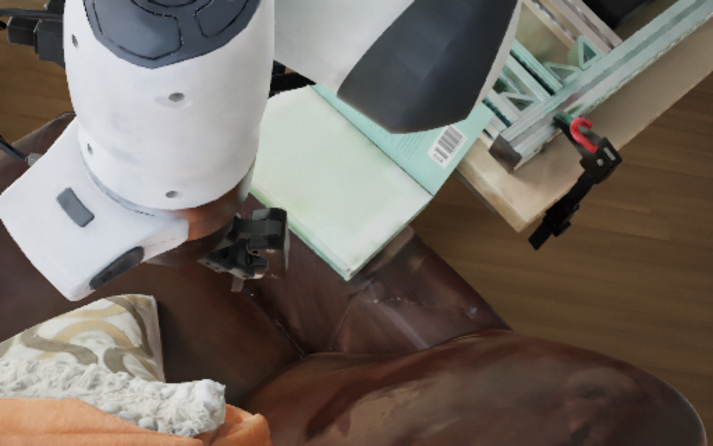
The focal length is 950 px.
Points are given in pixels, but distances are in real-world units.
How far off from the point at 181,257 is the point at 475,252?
4.611 feet

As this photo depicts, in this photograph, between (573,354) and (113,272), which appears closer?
(113,272)

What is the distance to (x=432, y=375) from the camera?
1000mm

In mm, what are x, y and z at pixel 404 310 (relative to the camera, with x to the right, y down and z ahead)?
(56, 101, 1093)

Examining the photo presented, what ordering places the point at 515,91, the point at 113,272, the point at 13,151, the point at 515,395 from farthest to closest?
1. the point at 515,91
2. the point at 515,395
3. the point at 13,151
4. the point at 113,272

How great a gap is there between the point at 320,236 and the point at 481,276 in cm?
86.5

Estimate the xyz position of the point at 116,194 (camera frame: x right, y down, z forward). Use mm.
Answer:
(-115, -14, 452)

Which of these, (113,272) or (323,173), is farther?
(323,173)

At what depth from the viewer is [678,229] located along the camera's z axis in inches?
79.26

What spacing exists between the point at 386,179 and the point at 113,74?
0.79m

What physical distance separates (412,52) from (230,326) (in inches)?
33.87

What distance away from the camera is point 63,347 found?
1024mm

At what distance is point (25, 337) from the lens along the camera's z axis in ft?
3.44

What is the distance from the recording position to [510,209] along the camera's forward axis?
109.3cm

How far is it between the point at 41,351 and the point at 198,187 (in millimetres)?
651

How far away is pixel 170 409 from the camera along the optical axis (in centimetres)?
75.0

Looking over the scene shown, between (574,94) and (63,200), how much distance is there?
805mm

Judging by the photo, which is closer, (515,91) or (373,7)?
(373,7)

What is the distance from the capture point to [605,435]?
0.88 meters

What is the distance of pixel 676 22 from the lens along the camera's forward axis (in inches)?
48.13

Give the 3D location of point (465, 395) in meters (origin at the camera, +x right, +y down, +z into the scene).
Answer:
(0.108, 0.171, 0.938)

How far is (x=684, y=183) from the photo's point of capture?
81.38 inches

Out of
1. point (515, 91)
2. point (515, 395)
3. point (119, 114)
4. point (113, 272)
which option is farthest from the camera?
point (515, 91)
